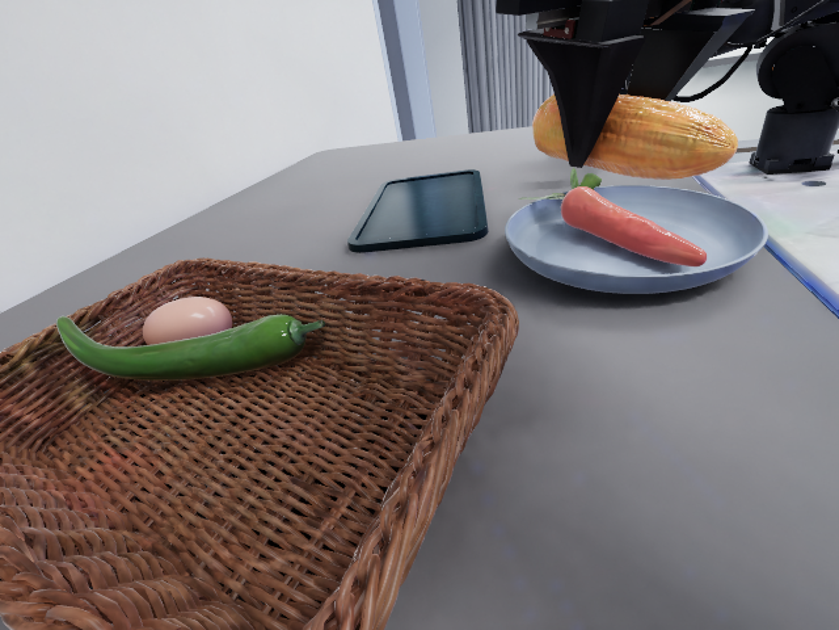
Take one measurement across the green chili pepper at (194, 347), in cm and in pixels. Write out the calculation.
Real span ≈ 14.2 cm
Edge pixels: (66, 348), (303, 347)
Span in pixels = sqrt((303 - 66)^2 + (348 - 347)^2) = 237 px
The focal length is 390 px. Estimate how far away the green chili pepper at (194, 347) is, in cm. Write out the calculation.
Distance from the camera = focal length * real span / span in pixels = 390 * 14.2 / 237 = 23.4 cm
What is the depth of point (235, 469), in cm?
19.3
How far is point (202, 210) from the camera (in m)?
0.709
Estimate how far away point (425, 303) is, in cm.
22.5
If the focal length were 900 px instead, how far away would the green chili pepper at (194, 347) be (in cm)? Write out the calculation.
Distance from the camera = focal length * real span / span in pixels = 900 * 14.2 / 237 = 53.9 cm
